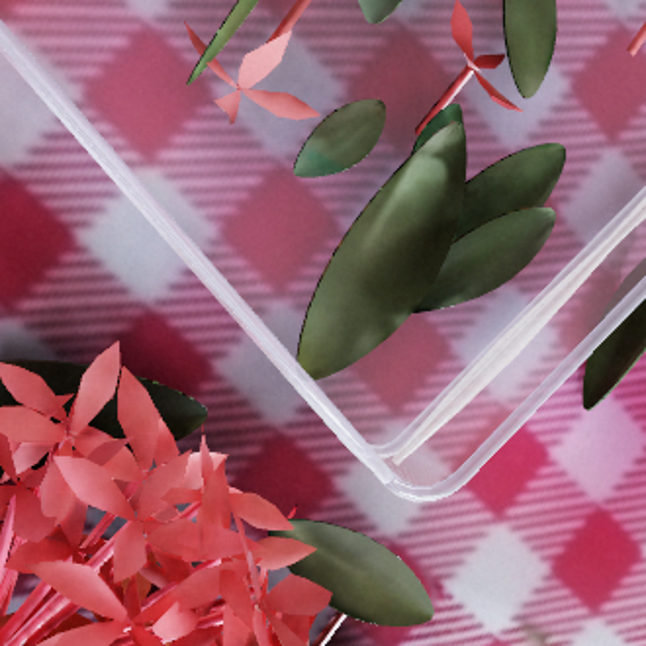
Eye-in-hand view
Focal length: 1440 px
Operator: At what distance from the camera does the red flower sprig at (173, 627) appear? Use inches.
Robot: 5.3 inches.
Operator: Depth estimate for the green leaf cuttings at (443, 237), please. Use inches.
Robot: 6.3 inches.
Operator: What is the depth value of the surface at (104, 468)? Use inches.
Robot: 5.4 inches.
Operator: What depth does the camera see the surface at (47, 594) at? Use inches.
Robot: 5.9 inches.
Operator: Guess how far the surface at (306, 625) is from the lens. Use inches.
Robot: 5.8 inches.
